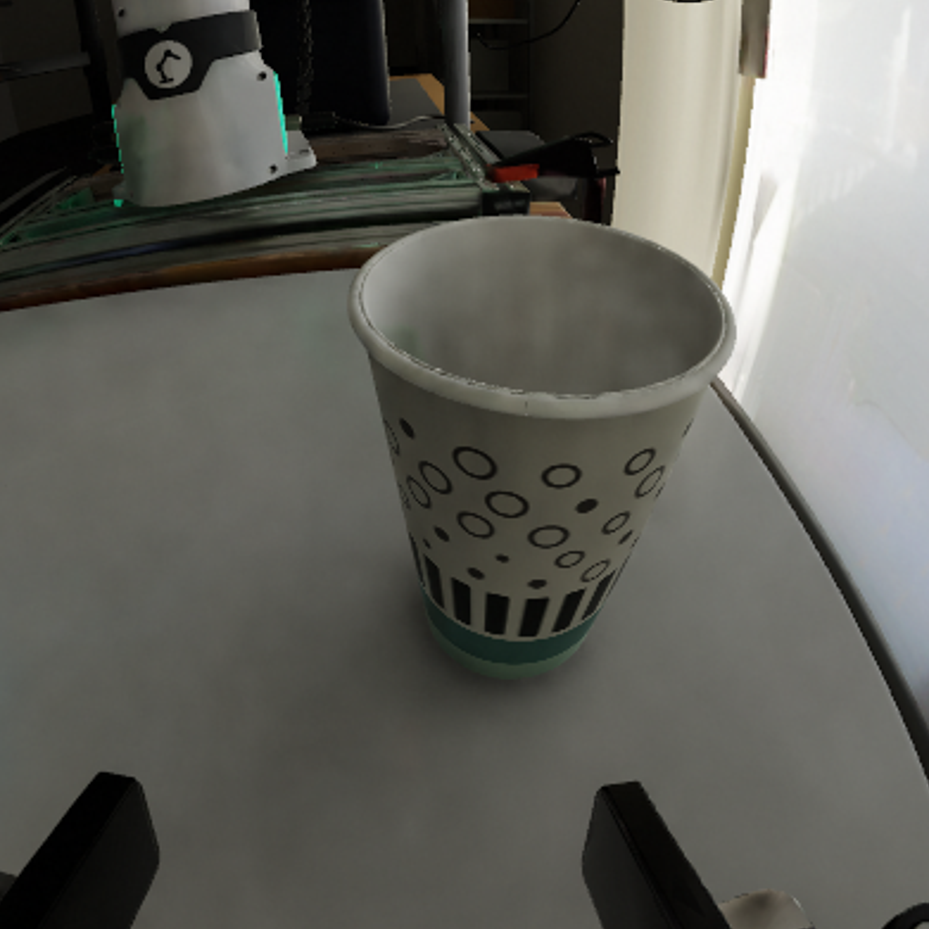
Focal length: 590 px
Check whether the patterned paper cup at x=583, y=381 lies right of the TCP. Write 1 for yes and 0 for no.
1

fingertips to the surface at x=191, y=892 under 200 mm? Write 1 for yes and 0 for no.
1

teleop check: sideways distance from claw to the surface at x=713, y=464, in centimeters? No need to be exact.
right: 15 cm

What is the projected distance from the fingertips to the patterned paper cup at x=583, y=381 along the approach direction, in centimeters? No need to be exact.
9 cm

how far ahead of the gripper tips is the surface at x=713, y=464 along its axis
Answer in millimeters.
149 mm

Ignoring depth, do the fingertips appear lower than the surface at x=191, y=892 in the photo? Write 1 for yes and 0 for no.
0

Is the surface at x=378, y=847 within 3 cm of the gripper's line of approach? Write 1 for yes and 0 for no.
0

